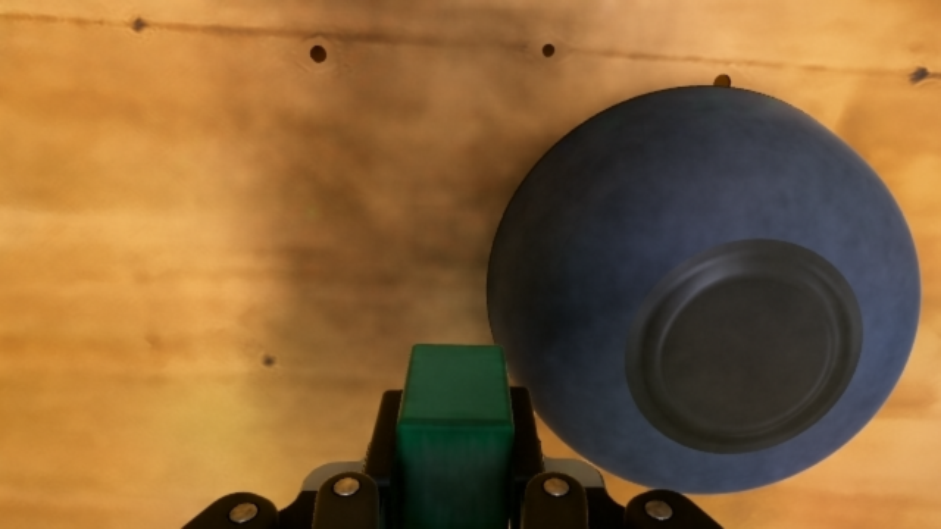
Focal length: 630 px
Input: Would you mind estimating how wide the bowl is?
Output: It's about 15.2 cm across.
Input: Depth estimate for the bowl, please.
Output: Depth: 20.0 cm.
